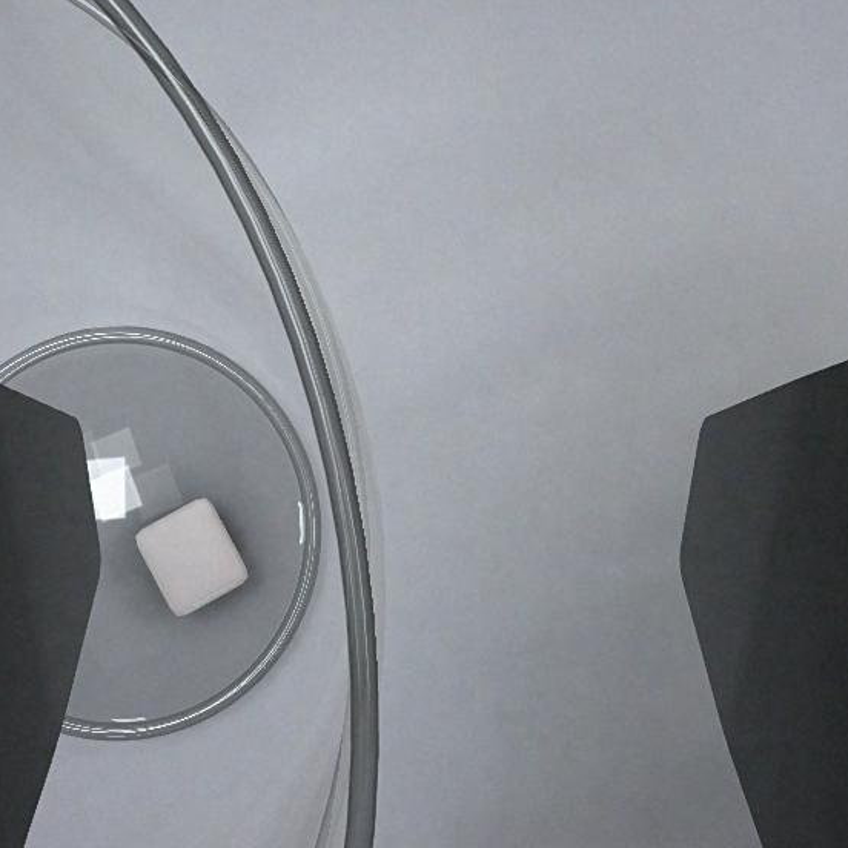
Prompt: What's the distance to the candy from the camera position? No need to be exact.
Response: 20 cm

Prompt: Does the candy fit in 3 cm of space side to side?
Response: Yes

